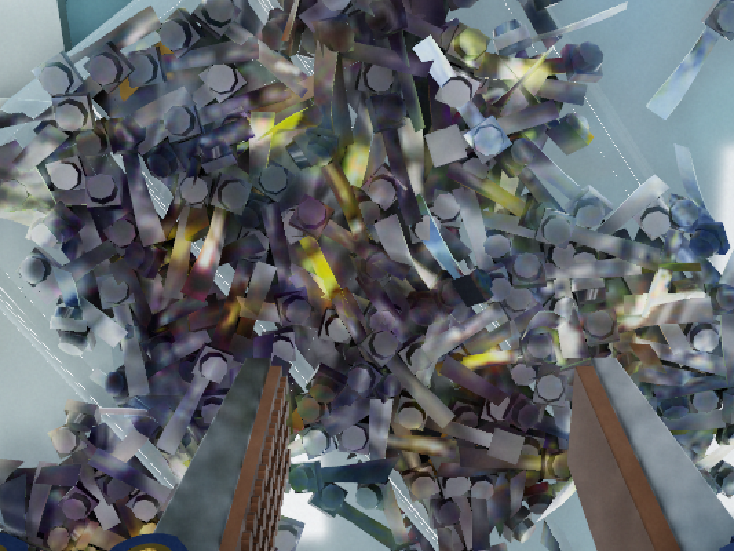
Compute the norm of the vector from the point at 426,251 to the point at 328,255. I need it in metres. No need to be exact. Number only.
0.02
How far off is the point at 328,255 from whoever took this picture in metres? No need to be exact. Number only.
0.21
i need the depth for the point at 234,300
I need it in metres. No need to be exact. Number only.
0.21
